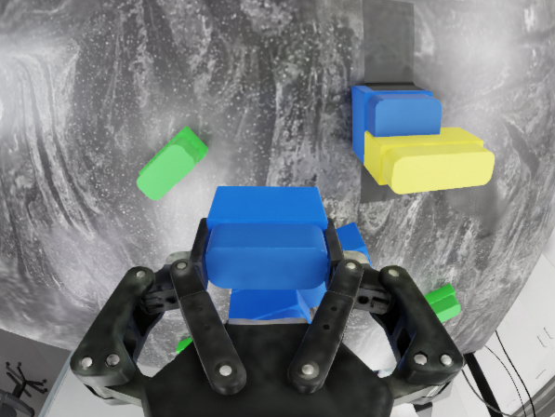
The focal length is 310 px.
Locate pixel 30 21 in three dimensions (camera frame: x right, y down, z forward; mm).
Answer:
(-251, -186, 200)

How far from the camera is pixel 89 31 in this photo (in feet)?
0.710

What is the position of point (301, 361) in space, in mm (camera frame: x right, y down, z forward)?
(8, 48, 89)

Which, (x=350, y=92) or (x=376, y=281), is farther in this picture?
(x=350, y=92)

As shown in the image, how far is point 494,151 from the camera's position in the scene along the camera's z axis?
0.295 m

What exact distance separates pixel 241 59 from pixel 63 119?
19.5 centimetres

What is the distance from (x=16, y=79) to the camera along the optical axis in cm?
22.7

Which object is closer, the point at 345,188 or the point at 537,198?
the point at 345,188

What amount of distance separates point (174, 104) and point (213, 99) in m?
0.037

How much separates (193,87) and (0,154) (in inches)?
10.63

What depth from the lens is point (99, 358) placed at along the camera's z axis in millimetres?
86

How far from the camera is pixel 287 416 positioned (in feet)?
0.258

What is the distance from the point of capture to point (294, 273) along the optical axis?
15.0cm

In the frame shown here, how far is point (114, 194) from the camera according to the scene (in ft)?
0.993

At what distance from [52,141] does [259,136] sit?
228mm

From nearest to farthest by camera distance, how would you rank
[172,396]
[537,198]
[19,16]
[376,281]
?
[172,396], [376,281], [19,16], [537,198]

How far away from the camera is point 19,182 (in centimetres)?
28.8
